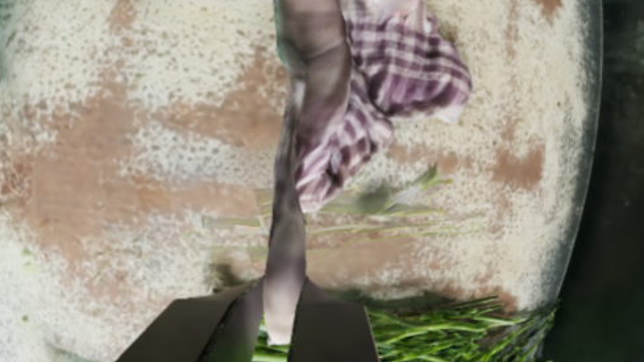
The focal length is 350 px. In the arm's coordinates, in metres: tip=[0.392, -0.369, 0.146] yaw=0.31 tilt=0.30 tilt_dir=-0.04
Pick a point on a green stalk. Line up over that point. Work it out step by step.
Green stalk: pixel (408, 323)
Going straight down, the gripper lands at: (249, 188)
Offset right in the image ≈ 0.115 m
Offset up in the image ≈ -0.112 m
Image right, in the arm's axes = (cos(yaw), sin(yaw)) = (cos(0.31), sin(0.31)) = (0.952, 0.305)
Image up, in the arm's axes = (-sin(yaw), cos(yaw)) = (-0.305, 0.952)
Move = offset right · image right + offset up · image up = 0.115 · (0.952, 0.305) + (-0.112) · (-0.305, 0.952) = (0.144, -0.072) m
Goal = tip + move = (0.392, -0.369) + (0.144, -0.072) = (0.536, -0.441) m
Length of the move = √(0.144² + (-0.072)²) = 0.161 m
Lined up before the move (within 0.02 m)? 0.161 ≥ 0.02, so no
